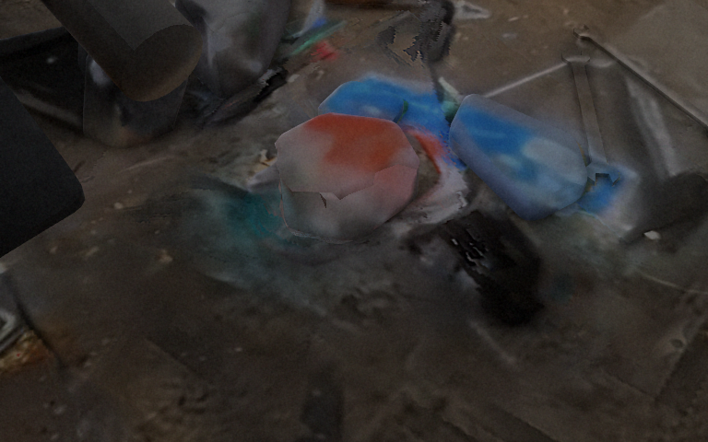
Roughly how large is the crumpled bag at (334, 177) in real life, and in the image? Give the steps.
Actual size ≈ 11.1 cm
Opposite edges: (279, 183), (419, 170)
Apparent size = √((419 − 279)² + (183 − 170)²) = 141 px
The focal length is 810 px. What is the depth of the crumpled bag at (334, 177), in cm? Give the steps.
Depth = focal length × actual size / apparent size = 810 × 11.1 / 141 = 63.8 cm
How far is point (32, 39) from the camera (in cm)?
79.0
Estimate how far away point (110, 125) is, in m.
0.685
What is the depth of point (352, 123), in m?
0.638
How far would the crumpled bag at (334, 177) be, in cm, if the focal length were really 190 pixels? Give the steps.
Depth = focal length × actual size / apparent size = 190 × 11.1 / 141 = 15.0 cm
